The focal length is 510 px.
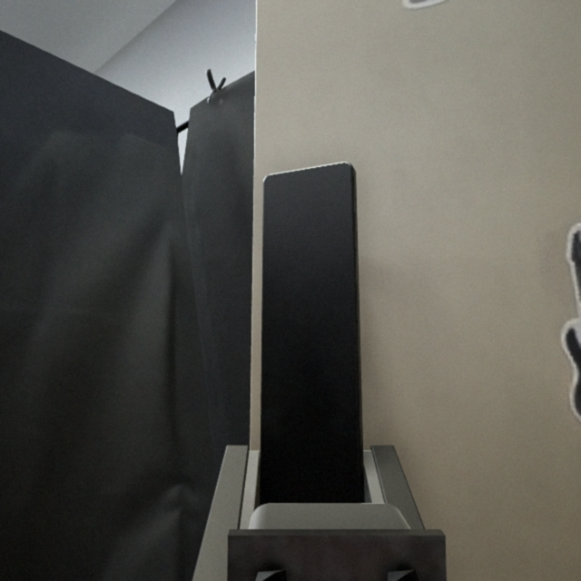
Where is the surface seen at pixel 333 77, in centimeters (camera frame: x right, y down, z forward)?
(1.7, -8.4, 20.2)

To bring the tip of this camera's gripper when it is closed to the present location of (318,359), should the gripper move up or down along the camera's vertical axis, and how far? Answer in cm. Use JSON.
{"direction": "up", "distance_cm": 3.9}

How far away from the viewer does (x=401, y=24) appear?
19.5 cm

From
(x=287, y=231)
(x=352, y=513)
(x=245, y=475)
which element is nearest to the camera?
(x=352, y=513)

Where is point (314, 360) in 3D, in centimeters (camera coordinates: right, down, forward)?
(0.7, 2.0, 14.8)

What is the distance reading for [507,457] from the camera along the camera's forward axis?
156mm

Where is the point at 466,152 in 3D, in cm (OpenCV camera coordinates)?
(6.1, -4.8, 17.7)

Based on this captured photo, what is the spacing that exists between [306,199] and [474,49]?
0.287ft

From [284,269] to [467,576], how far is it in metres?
0.11

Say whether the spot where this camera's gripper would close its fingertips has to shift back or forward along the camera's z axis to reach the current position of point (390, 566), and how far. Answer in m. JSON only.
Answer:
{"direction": "back", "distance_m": 0.089}

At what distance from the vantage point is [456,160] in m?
0.18

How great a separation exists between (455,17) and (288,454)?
0.16 meters

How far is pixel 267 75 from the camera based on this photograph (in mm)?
214

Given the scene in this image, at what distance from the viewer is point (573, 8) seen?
0.17m

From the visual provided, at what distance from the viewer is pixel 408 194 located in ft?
0.60

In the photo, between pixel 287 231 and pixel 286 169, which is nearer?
pixel 287 231

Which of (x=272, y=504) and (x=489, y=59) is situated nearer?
(x=272, y=504)

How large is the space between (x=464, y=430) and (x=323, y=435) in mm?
49

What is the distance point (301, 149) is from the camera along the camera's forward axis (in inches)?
7.95

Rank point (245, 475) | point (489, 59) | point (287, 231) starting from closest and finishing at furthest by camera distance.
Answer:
point (245, 475) < point (287, 231) < point (489, 59)

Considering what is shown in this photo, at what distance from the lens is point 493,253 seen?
16.8 cm

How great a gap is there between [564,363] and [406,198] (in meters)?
0.07

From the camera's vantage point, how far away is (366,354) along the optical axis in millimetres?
178

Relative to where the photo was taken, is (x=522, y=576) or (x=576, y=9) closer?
(x=522, y=576)

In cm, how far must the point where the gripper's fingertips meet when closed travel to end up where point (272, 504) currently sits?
7.7

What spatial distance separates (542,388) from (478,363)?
19 millimetres

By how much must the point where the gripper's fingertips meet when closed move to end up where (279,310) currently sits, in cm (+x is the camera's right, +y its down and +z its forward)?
(-0.9, -5.2, 0.3)
